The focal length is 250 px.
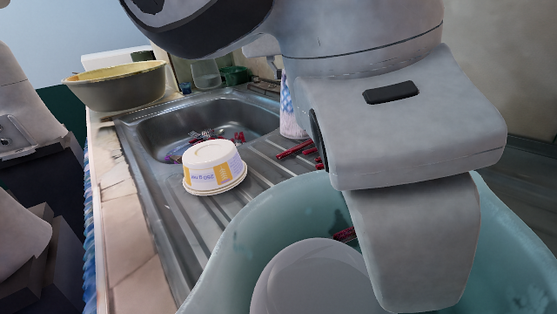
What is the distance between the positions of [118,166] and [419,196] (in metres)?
0.53

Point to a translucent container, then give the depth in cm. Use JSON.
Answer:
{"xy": [206, 76], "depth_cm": 91.1}

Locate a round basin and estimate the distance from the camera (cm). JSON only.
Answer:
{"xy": [142, 88], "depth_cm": 80.3}

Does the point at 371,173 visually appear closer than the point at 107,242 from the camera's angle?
Yes

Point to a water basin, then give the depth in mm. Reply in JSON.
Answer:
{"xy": [83, 76], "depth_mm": 893}

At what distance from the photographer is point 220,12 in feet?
0.38

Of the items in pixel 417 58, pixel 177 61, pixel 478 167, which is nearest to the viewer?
pixel 478 167

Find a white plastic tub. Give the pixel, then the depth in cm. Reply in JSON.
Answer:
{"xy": [203, 163], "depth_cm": 37.3}

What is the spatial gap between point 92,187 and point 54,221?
0.08 meters

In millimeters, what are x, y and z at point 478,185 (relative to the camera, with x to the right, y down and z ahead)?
(156, 22, 195)

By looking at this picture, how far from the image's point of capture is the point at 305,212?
0.902 ft

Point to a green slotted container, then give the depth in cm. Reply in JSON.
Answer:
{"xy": [229, 74], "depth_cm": 92.0}

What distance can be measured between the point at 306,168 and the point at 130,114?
2.152 feet

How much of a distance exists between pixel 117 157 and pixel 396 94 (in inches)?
22.28

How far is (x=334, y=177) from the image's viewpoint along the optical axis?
0.10m

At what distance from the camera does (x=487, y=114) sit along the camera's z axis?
0.09m

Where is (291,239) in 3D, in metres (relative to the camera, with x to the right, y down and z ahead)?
(0.015, 0.090, 0.274)

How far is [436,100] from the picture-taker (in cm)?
9.7

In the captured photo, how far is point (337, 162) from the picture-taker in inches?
3.68

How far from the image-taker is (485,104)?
92mm

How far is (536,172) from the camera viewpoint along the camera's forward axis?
0.33 m

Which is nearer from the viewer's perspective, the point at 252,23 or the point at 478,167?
the point at 478,167
